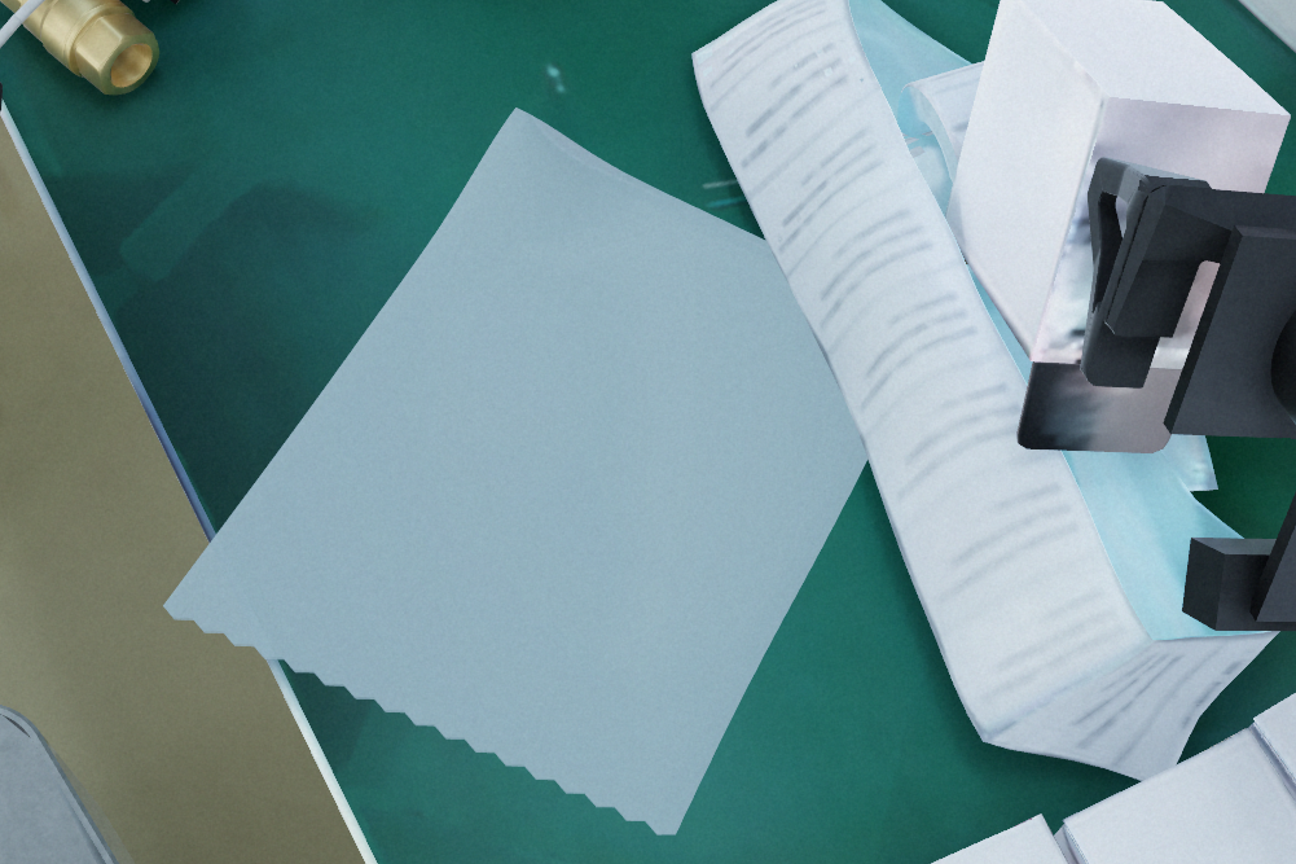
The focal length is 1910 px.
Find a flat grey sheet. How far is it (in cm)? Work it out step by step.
Pixel: (550, 447)
Opposite edges: (343, 362), (795, 594)
Apparent size = sqrt((795 - 343)^2 + (594 - 362)^2) = 508 px
Real size: about 20.1 cm
Distance = focal length * real size / apparent size = 1910 * 20.1 / 508 = 75.6 cm
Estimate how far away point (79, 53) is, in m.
0.77
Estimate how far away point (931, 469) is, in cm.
71.9
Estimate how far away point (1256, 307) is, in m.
0.53
